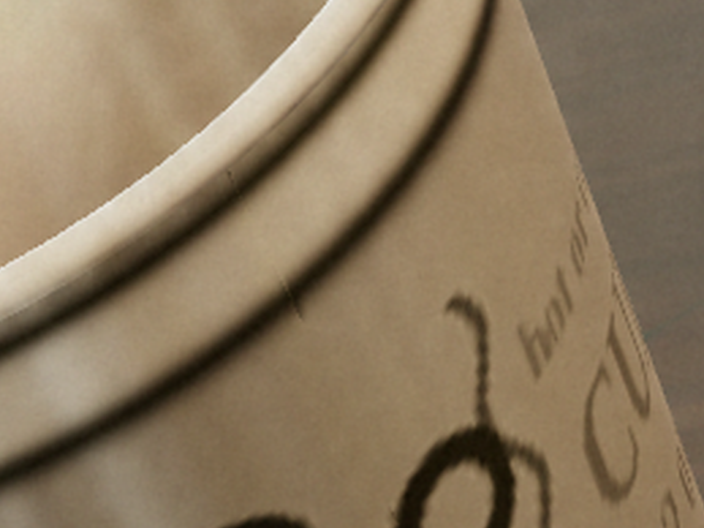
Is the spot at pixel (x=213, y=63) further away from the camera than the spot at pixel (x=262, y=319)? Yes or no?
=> yes
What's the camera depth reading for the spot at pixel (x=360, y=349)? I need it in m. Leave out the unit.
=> 0.453
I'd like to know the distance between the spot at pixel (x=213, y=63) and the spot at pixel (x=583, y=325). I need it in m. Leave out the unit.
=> 0.055
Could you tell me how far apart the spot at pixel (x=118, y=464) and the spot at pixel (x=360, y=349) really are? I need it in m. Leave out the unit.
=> 0.019
